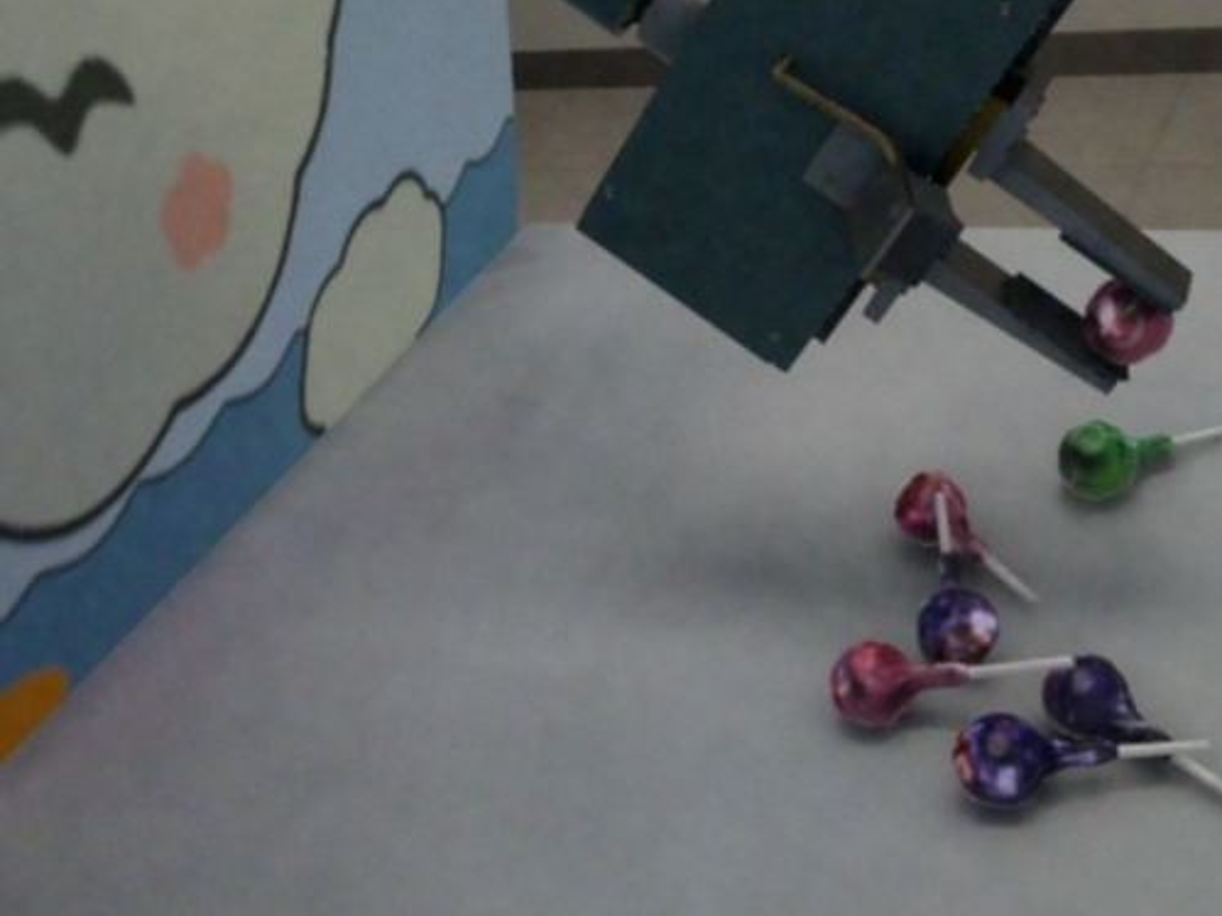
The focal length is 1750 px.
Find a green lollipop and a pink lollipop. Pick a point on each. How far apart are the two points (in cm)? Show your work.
Green lollipop: pixel (1088, 471), depth ≈ 64.1 cm
Pink lollipop: pixel (1110, 312), depth ≈ 52.8 cm
Gap in the image plane ≈ 6.0 cm
Depth gap = 64.1 - 52.8 = 11.3 cm
Straight-line distance = sqrt(gap in the image plane^2 + depth gap^2) = sqrt(6.0^2 + 11.3^2) = 12.8 cm
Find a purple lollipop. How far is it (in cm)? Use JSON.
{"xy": [1000, 748], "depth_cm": 51.0}
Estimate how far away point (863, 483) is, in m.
0.692
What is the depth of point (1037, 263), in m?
0.837
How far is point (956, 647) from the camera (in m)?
0.565
